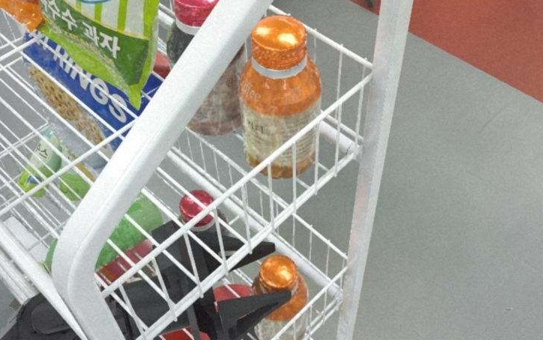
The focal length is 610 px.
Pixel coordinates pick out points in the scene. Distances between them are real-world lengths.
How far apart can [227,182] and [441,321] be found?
0.640 m

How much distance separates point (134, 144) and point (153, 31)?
0.285m

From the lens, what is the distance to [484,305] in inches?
54.93

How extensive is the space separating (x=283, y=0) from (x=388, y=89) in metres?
1.755

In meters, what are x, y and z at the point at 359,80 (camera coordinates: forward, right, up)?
(1.852, 0.265, 0.268)

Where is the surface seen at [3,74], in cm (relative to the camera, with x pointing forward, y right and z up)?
(192.3, -83.7, 29.7)

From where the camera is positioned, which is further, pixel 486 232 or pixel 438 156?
pixel 438 156

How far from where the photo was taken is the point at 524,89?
1806 millimetres

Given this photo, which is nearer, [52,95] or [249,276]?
[52,95]

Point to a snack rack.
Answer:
(204, 54)

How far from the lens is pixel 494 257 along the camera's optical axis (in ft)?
4.821

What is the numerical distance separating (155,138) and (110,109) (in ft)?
1.378

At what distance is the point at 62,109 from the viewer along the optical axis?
77.2 cm

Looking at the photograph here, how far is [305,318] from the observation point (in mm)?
658

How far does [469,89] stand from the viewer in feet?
5.953

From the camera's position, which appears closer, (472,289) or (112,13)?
(112,13)

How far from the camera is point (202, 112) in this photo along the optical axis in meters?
0.499

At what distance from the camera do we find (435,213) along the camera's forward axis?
1.553 m
